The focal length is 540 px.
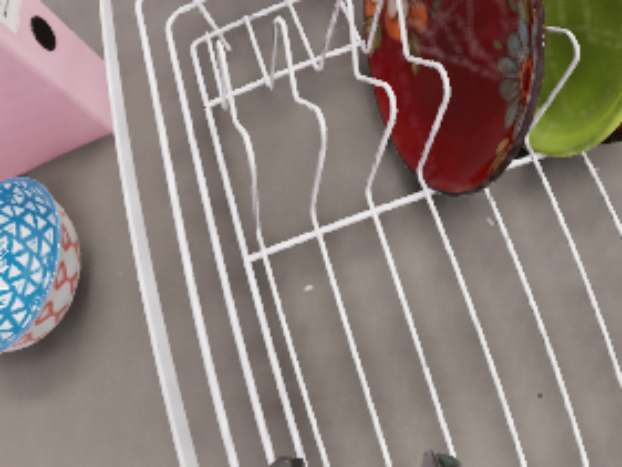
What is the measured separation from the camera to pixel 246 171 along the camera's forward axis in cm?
33.5

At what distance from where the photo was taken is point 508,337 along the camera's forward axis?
0.853ft

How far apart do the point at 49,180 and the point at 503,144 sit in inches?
12.99

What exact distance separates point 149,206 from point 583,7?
0.281 meters

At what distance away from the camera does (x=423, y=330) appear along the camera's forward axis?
0.273 meters

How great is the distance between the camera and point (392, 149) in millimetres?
313

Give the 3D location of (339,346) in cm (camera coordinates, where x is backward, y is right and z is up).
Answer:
(-28.2, 1.5, -6.0)

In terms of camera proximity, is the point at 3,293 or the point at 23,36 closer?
the point at 23,36

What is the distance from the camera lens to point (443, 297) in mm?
276

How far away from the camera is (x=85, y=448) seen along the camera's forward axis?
0.304 m

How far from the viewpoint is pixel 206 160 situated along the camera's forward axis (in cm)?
34.7

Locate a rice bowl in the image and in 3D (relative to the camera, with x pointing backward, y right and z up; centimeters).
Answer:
[21, 282], at (-34.7, -20.8, -2.7)

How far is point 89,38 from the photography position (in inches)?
16.97

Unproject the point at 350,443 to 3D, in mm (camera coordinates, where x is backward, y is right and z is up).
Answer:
(-263, 21, -109)

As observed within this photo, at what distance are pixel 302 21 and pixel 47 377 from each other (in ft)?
0.997

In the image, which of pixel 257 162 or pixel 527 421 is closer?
pixel 527 421

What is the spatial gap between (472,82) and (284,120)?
0.451ft
